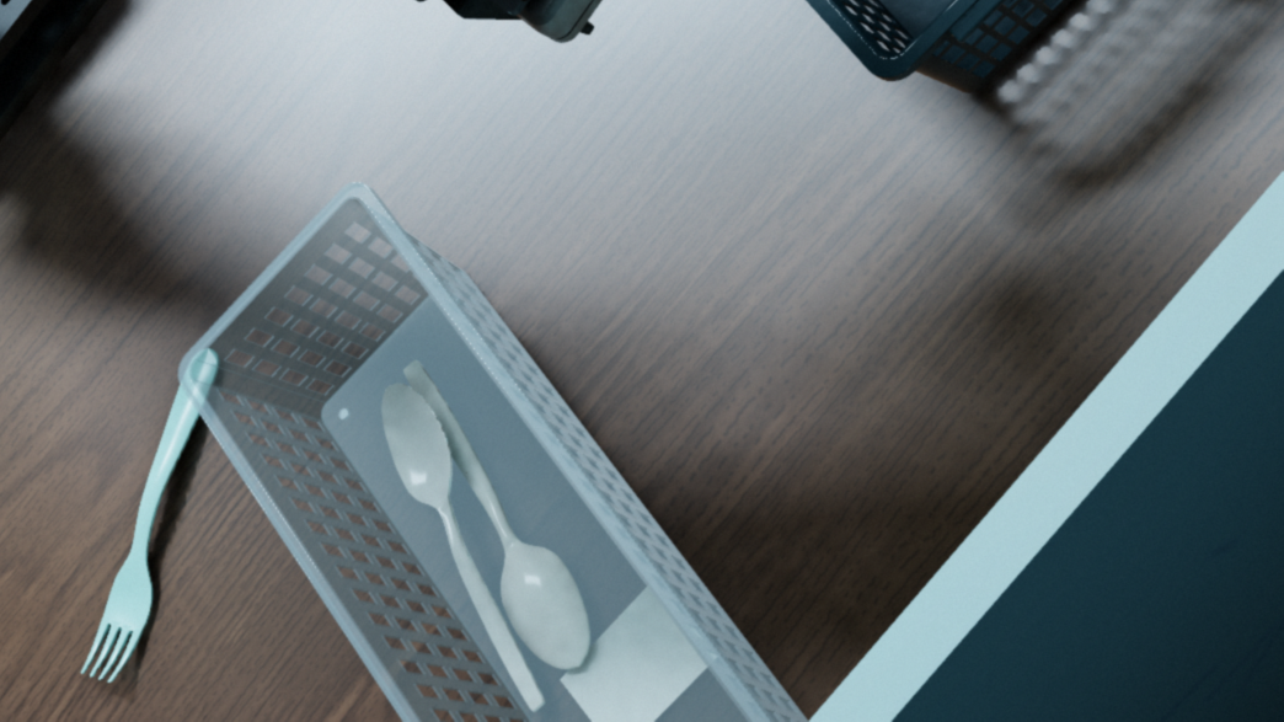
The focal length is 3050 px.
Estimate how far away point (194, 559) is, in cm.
144.1
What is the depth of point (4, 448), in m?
1.526
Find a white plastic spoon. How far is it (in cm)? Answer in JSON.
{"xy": [555, 602], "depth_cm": 131.2}
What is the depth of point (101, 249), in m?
1.531
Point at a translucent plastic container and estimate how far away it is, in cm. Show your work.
Pixel: (555, 502)
Edge pixels: (343, 631), (593, 439)
Apparent span = sqrt((593 - 343)^2 + (631 - 439)^2) = 315 px
Real span: about 13.7 cm
Distance = focal length * real span / apparent span = 3050 * 13.7 / 315 = 132.7 cm
